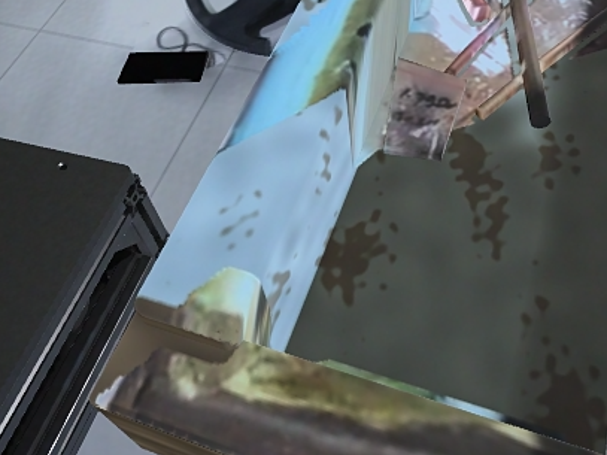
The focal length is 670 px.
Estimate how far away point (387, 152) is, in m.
0.271
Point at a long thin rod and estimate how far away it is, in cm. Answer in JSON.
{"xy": [522, 42], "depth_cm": 28.4}
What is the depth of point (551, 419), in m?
0.204
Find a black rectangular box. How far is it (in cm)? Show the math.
Position in the image: (161, 64)
Edges: (122, 68), (205, 66)
Size in the image = √((205 - 122)² + (68 - 66)²) = 83 px
Physical size ≈ 14.7 cm
Depth = focal length × physical size / size in the image = 670 × 14.7 / 83 = 118.7 cm
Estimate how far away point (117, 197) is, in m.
0.533
